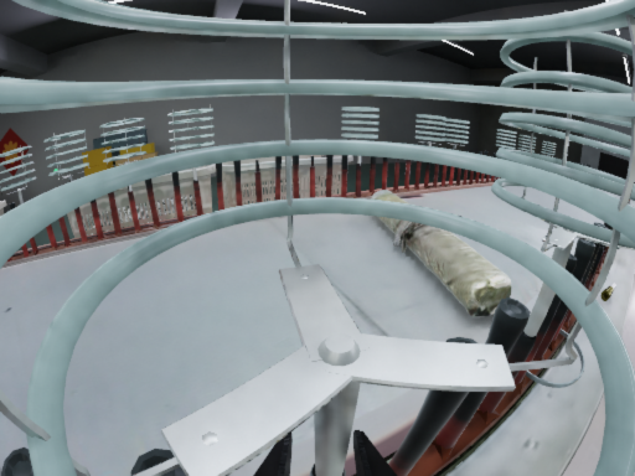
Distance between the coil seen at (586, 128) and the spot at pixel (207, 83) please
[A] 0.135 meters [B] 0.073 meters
A
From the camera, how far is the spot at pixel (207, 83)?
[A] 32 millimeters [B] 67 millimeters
B
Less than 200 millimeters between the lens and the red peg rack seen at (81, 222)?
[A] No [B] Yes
A
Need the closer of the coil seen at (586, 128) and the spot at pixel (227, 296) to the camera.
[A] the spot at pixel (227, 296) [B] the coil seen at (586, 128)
B
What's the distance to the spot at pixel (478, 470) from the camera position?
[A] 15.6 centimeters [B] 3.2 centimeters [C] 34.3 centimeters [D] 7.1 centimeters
A
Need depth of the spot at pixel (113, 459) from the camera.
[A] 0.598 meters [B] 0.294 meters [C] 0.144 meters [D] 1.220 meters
C
